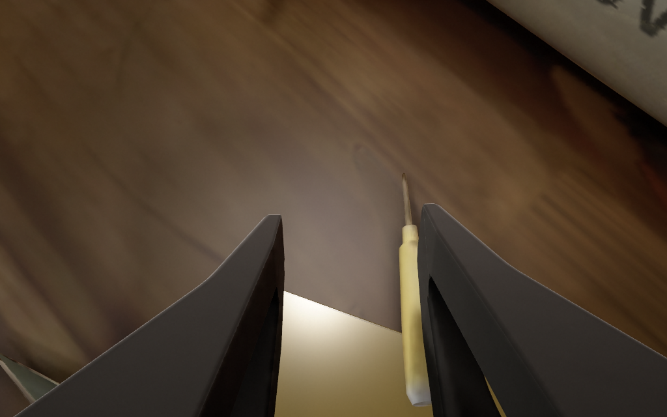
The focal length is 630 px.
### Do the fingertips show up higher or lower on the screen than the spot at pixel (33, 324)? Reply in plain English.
The fingertips are higher in the 2D image.

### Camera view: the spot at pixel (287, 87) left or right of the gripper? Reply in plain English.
Compared with the jaws, the spot at pixel (287, 87) is off to the left.

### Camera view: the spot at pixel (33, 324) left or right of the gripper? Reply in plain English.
Compared with the jaws, the spot at pixel (33, 324) is off to the left.

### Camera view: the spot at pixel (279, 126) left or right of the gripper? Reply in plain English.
Compared with the jaws, the spot at pixel (279, 126) is off to the left.

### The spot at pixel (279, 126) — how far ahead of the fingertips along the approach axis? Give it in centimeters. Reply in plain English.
Along where the gripper points, the separation between its tips and the spot at pixel (279, 126) is 7.3 cm.

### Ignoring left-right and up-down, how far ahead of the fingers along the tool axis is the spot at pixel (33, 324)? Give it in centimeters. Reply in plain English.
Measured along the approach axis, the fingertips are short of the spot at pixel (33, 324) by 2.4 cm.

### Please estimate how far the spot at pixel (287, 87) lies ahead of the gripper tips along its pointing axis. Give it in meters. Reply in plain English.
Looking down the gripper's axis, the fingertips are behind the spot at pixel (287, 87) by 0.084 m.

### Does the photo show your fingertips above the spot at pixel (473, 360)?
Yes.

